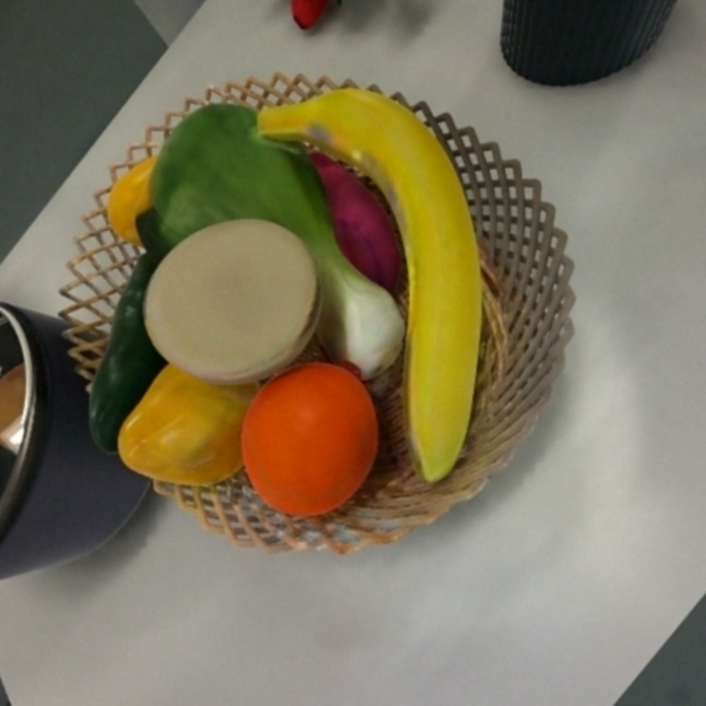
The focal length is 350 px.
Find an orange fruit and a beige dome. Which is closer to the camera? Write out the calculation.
Orange fruit: at (297, 467), depth: about 13.7 cm
Beige dome: at (226, 270), depth: about 15.8 cm
Depths: 13.7 < 15.8
Closer to the camera: orange fruit
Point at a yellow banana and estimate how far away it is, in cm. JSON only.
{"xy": [431, 197], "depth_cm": 15.6}
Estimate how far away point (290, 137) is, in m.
0.182
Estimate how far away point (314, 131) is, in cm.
17.6
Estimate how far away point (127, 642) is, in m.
0.236
